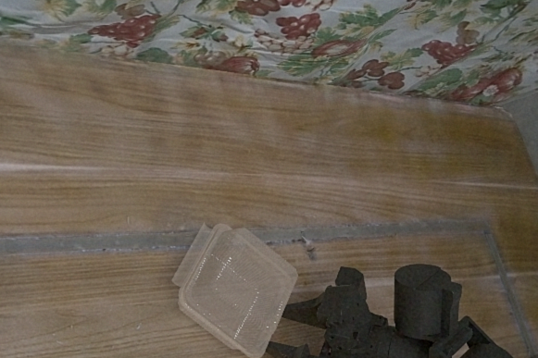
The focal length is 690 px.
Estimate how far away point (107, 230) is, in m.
0.83
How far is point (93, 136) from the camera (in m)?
0.87
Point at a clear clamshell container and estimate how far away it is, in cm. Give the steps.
Location: (231, 261)
Edges: (184, 257), (282, 313)
Size in the image = sqrt((282 - 184)^2 + (313 - 257)^2) = 113 px
Real size: about 13.1 cm
Depth = focal length * real size / size in the image = 690 * 13.1 / 113 = 80.0 cm
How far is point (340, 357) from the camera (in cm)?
78.8
